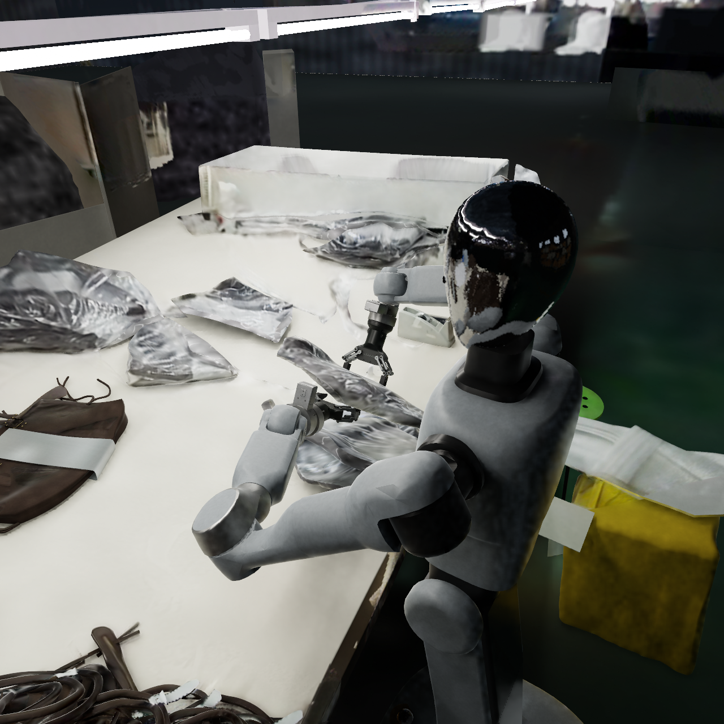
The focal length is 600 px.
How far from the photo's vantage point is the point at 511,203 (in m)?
0.731

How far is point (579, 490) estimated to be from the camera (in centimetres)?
186.0

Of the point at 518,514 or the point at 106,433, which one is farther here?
the point at 106,433

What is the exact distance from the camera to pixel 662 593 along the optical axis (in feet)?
5.831

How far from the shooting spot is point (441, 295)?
1.481 m

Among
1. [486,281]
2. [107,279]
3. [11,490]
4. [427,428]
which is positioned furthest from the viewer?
[107,279]

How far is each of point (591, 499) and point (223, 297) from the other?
59.59 inches

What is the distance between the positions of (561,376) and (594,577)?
48.07 inches

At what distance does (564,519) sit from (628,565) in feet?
0.796

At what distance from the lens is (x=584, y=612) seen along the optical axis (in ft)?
6.404

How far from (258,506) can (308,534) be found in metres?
0.213

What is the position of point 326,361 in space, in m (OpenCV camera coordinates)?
(-0.091, -0.001, 1.540)

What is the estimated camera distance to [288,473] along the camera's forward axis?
1.113m

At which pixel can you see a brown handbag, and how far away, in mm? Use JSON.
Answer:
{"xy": [30, 479], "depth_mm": 1566}

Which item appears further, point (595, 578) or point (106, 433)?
point (595, 578)

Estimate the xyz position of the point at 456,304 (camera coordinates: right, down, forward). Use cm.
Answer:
(12.9, -7.9, 82.3)

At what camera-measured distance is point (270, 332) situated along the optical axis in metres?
2.177

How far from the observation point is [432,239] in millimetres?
2865
